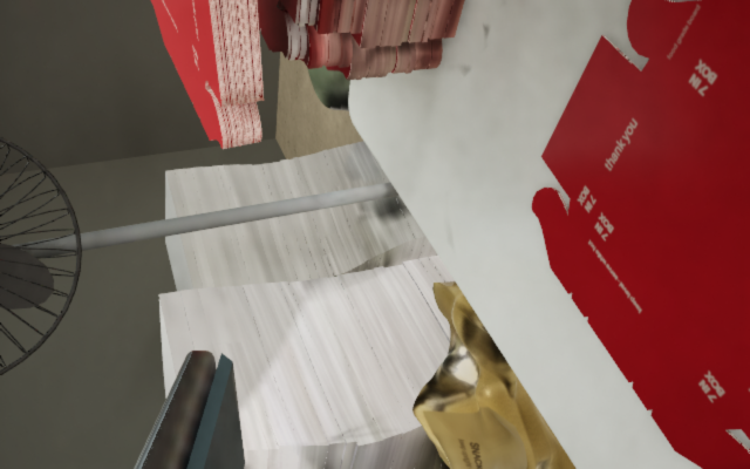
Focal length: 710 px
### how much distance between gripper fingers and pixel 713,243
35.2 cm

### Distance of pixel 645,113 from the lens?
44.2 cm

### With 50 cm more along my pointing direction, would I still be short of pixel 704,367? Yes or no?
no

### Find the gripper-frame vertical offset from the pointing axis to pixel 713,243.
12.8 cm down

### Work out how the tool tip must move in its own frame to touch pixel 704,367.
18.2 cm right; 20.6 cm down; 26.1 cm forward

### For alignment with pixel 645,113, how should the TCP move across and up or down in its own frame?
14.8 cm right; 7.2 cm down

